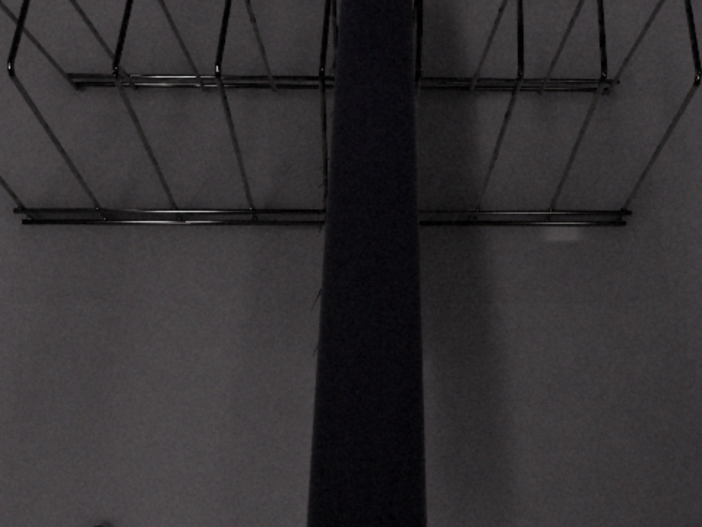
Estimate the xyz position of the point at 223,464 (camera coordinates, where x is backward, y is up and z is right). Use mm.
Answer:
(-307, -89, -56)

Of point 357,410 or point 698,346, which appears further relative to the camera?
point 698,346

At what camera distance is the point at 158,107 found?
1.236ft

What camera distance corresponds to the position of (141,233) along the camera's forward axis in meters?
0.349

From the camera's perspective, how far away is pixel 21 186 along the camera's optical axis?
1.182 ft

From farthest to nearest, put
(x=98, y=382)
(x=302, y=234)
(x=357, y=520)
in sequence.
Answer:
(x=302, y=234)
(x=98, y=382)
(x=357, y=520)

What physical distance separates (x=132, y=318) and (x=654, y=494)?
0.829 feet

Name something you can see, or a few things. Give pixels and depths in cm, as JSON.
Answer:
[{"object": "silver wire rack", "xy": [196, 75], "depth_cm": 36.2}]

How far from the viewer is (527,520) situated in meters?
0.296

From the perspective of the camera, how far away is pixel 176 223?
0.347 metres

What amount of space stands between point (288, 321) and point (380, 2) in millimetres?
153

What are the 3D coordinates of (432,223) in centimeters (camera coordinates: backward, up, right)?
(-34.5, 2.0, 4.1)

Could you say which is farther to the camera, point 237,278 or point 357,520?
point 237,278

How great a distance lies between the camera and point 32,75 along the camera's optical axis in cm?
38.5

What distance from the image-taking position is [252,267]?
342 mm

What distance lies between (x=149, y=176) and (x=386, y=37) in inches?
6.75

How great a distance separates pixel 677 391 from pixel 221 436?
0.212 metres

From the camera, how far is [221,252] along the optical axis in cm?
34.5
